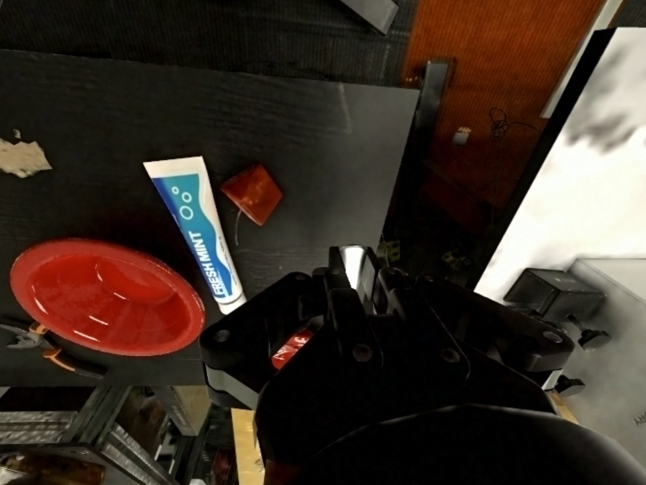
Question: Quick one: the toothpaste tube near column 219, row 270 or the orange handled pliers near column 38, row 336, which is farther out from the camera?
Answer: That would be the orange handled pliers.

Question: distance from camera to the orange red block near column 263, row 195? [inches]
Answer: 8.6 in.

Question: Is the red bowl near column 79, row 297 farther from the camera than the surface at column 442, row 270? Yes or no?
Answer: No

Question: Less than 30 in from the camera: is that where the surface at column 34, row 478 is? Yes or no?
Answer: Yes

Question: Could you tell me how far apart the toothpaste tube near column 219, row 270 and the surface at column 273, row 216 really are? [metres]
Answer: Close to 0.080 m.

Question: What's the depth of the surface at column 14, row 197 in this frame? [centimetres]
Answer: It's roughly 22.5 cm from the lens.

